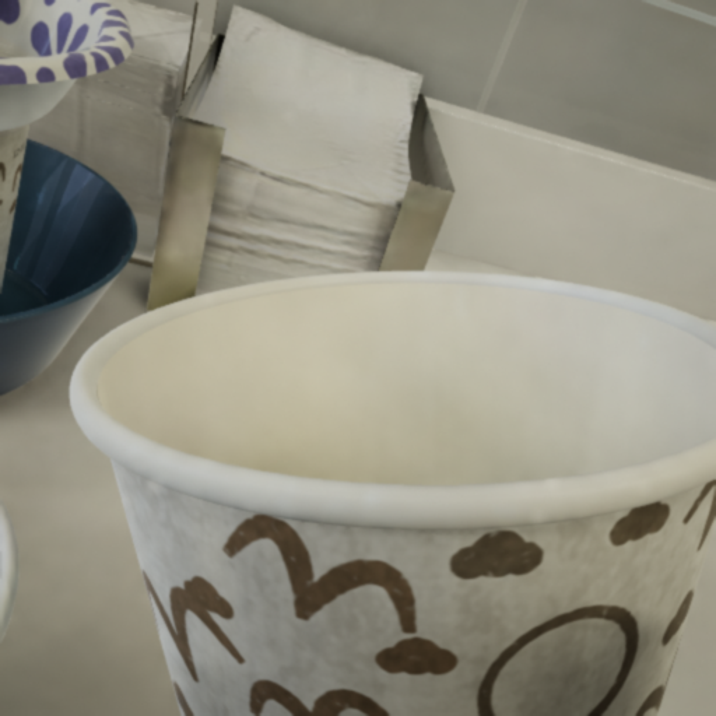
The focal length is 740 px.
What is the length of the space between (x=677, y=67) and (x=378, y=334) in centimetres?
47.1

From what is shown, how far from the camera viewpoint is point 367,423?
0.147m

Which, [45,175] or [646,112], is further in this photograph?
[646,112]

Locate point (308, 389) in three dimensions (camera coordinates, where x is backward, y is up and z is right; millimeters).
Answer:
(-142, -6, -10)

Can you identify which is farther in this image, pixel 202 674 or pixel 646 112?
pixel 646 112

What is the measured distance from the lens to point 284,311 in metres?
0.137

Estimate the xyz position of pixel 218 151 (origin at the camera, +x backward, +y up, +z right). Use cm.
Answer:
(-35.1, 9.8, -6.6)

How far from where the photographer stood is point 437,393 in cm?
14.6

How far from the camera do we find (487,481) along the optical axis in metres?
0.146

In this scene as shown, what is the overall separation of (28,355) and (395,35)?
0.329 m

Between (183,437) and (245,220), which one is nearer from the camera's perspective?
(183,437)

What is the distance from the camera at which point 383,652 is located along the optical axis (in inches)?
2.83

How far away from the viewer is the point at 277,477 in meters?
0.065

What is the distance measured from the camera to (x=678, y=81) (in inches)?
20.40

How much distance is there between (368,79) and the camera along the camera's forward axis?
0.469m

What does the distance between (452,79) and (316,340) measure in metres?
0.423

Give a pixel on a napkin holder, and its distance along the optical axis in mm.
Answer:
[185, 218], 371 mm

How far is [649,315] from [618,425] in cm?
2.0
